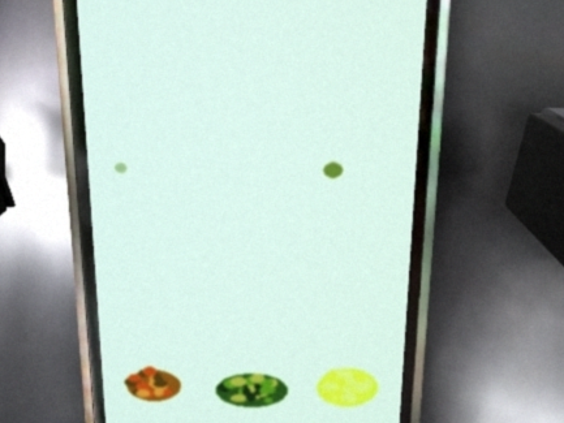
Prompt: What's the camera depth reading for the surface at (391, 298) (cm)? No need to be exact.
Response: About 10 cm.

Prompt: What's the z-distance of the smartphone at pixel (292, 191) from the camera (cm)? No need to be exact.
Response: It's about 9 cm away.

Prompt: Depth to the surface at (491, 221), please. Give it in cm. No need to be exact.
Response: 11 cm.

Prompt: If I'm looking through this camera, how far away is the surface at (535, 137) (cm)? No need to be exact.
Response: That's 8 cm.

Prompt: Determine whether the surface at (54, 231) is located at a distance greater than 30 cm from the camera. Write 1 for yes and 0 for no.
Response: 0

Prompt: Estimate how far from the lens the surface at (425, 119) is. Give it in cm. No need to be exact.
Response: The surface at (425, 119) sits about 9 cm away.

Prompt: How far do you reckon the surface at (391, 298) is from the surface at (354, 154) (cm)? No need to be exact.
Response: I get 3 cm.

